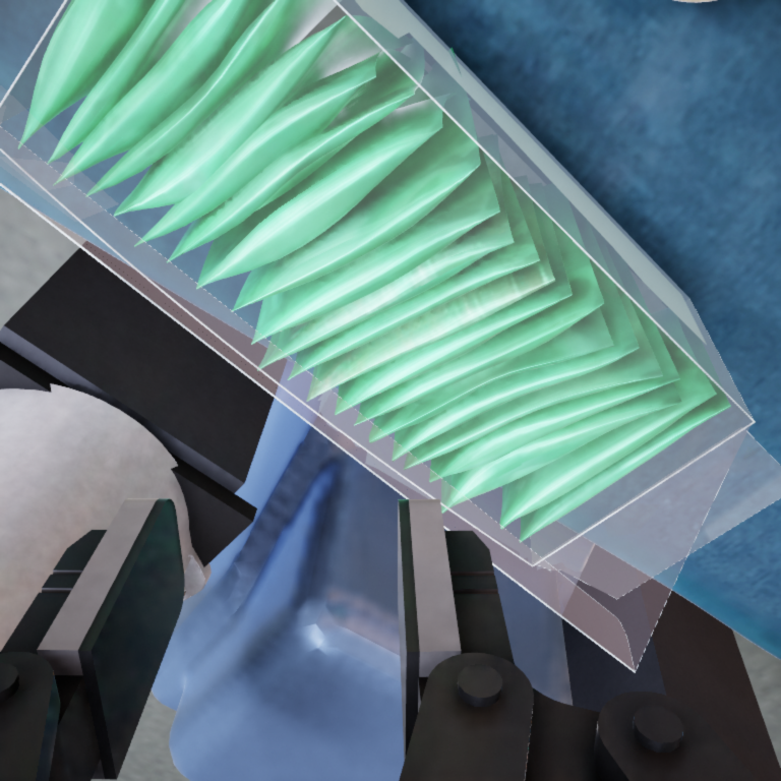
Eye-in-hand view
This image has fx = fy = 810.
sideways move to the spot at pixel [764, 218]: Right 16.8 centimeters.
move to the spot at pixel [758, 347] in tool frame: Right 18.0 centimeters, down 5.2 centimeters and forward 22.6 centimeters.
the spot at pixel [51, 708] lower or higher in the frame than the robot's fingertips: Lower.
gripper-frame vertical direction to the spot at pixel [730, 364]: Down.
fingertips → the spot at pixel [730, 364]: 29.1 centimeters.
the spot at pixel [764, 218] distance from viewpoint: 32.5 centimeters.
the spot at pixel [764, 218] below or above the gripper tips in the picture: Above.
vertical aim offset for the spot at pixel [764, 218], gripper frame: Up 0.8 centimeters.
